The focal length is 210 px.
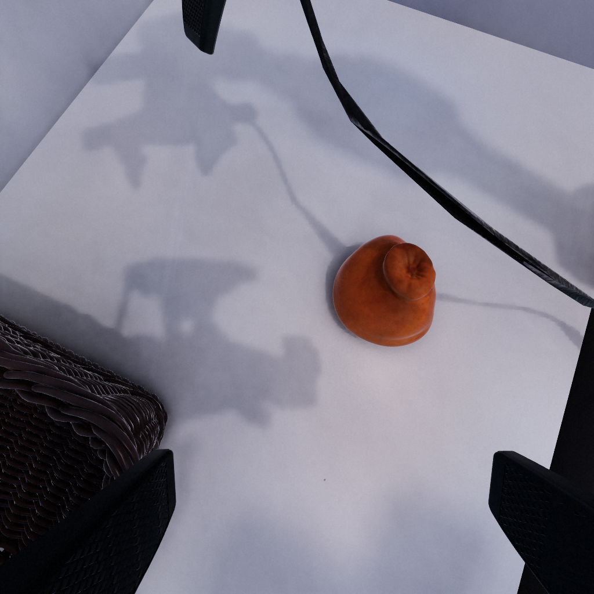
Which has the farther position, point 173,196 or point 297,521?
point 173,196

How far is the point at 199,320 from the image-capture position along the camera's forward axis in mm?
200

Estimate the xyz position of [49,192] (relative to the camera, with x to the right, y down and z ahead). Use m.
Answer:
(-0.264, -0.112, 0.225)

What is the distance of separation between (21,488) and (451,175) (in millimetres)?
472

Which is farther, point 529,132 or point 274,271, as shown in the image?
point 529,132

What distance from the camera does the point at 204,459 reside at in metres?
0.180

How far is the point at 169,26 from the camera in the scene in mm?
263

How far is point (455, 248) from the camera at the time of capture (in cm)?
20.9

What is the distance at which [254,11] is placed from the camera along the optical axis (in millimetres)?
265

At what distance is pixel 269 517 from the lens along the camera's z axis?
0.172 metres

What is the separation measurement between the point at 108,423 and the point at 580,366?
0.383 metres

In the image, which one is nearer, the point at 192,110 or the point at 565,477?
the point at 565,477

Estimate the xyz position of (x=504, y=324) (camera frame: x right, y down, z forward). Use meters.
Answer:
(0.193, 0.026, 0.196)

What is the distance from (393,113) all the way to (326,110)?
0.244ft

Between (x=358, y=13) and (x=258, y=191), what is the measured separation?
10.76 inches

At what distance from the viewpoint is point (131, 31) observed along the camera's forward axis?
0.262 metres

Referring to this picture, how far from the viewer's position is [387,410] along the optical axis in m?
0.185
